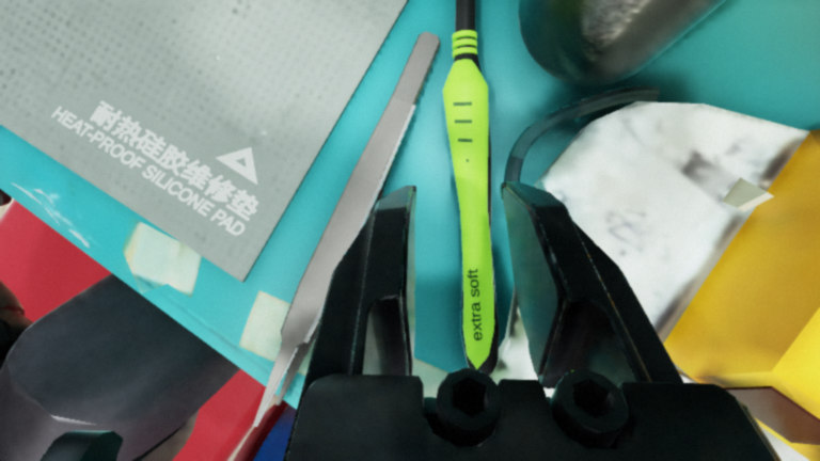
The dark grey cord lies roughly 46 mm from the fingertips.
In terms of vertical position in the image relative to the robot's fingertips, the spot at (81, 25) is further up.
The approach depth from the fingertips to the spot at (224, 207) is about 34 mm.
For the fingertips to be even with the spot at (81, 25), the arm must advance 87 mm.
